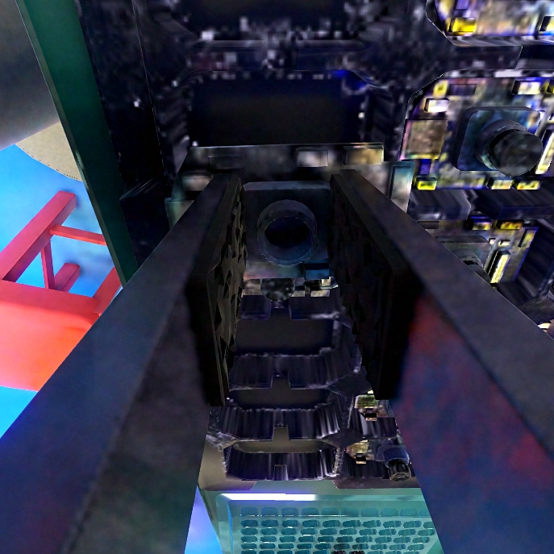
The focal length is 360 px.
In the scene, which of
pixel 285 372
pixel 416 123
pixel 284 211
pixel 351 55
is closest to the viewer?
pixel 284 211

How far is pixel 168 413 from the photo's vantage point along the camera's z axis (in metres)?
0.03

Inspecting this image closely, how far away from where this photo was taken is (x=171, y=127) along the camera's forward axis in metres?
0.12

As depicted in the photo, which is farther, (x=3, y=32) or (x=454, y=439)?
(x=3, y=32)

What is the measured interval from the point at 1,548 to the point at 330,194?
85 millimetres

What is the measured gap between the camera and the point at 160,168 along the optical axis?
5.66 inches

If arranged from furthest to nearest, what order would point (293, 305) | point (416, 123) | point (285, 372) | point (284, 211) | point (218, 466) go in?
1. point (218, 466)
2. point (285, 372)
3. point (293, 305)
4. point (416, 123)
5. point (284, 211)

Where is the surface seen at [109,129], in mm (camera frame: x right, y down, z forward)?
(-65, -57, 139)

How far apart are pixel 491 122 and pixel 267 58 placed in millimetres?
80

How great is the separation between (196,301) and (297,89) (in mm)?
111

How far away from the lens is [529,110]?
121 mm

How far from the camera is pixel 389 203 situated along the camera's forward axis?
0.06 meters

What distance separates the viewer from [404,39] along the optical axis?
0.10 metres

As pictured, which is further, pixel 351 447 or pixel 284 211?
pixel 351 447

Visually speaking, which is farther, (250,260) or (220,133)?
(220,133)

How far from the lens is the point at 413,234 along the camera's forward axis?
0.166 feet

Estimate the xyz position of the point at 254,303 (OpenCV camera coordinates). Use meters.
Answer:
(-0.011, 0.013, 0.173)

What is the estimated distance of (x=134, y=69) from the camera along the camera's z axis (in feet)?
0.40

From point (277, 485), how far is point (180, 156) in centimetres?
29.3

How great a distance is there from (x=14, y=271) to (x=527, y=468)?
929 mm

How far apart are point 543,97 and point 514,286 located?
8.6cm

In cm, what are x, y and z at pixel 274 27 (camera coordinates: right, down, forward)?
(-0.1, -8.3, 11.7)

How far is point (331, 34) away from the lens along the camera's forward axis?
11.8cm
